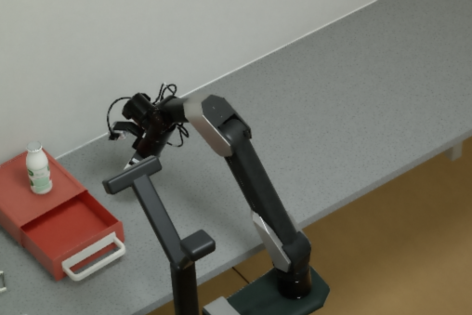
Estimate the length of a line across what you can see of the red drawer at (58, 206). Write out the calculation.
Physical size ≈ 20.5 cm
Endpoints: (20, 244), (81, 184)
Size in pixels = √((81 − 20)² + (244 − 184)²) = 86 px
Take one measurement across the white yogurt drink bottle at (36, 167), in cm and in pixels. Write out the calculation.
Physical size ≈ 5.2 cm
Endpoints: (27, 169), (49, 165)
Size in pixels = √((49 − 27)² + (169 − 165)²) = 22 px
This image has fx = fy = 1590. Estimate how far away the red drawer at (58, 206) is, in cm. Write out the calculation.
Distance = focal length × physical size ÷ size in pixels = 1590 × 20.5 ÷ 86 = 379.0 cm
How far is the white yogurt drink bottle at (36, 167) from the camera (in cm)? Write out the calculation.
Distance = focal length × physical size ÷ size in pixels = 1590 × 5.2 ÷ 22 = 375.8 cm
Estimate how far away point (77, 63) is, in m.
3.855
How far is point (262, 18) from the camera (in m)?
4.172
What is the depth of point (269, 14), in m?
4.181
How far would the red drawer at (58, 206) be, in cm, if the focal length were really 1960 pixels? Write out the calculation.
Distance = focal length × physical size ÷ size in pixels = 1960 × 20.5 ÷ 86 = 467.2 cm
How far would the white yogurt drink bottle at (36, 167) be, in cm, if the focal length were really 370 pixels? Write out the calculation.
Distance = focal length × physical size ÷ size in pixels = 370 × 5.2 ÷ 22 = 87.5 cm
